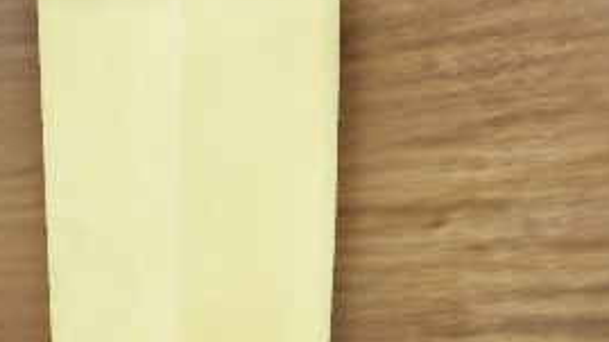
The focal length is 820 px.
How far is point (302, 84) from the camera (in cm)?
16.9
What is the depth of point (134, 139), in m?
0.172
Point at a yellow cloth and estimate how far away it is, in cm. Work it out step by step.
Location: (200, 340)
Edge pixels: (48, 212), (334, 212)
Span in pixels = 334 - 48 = 286 px
Actual span: about 6.5 cm
Distance from the camera = focal length * actual span / span in pixels = 820 * 6.5 / 286 = 18.6 cm
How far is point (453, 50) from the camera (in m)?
0.171
